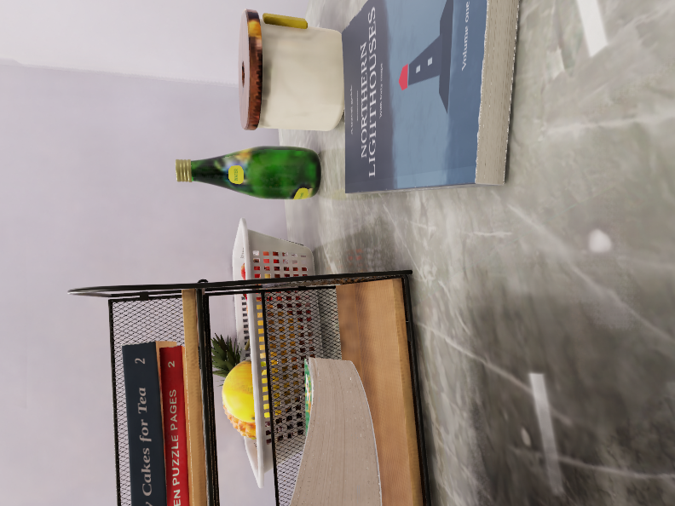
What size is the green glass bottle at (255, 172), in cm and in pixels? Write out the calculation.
Real size ≈ 16.3 cm
Opposite edges: (191, 172), (321, 172)
Apparent size = 321 - 191 = 130 px
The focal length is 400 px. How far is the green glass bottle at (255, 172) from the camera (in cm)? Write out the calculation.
Distance = focal length * real size / apparent size = 400 * 16.3 / 130 = 50.2 cm
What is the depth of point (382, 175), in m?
0.313
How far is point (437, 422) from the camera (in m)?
0.289
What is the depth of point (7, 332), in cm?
63.5
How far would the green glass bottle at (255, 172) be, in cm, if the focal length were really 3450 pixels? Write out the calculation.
Distance = focal length * real size / apparent size = 3450 * 16.3 / 130 = 432.6 cm
